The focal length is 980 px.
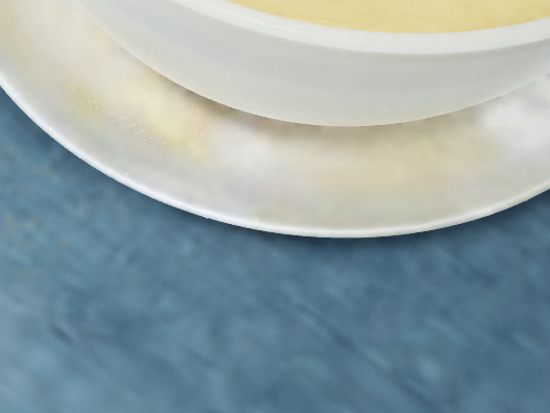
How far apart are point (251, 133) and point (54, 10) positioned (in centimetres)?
4.4

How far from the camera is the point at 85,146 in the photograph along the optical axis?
0.158m

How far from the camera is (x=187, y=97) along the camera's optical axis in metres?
0.173

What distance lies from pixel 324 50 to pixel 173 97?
0.063 m

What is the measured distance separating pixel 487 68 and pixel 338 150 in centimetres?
5.2

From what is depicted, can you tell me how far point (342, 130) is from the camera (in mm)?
174

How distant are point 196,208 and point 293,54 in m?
0.044

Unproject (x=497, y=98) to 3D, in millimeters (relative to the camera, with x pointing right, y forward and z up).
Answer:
(40, 181, 20)

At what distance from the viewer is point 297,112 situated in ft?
0.453

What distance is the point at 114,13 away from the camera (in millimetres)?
129

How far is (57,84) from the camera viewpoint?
0.551 feet

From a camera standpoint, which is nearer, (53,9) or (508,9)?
(508,9)

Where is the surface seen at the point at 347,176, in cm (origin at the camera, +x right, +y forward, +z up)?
(1.2, 16.9, 0.5)

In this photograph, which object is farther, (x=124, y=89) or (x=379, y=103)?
(x=124, y=89)

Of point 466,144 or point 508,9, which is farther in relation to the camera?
point 466,144

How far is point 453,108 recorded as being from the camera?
0.142 m

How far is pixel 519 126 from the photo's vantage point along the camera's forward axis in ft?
0.581
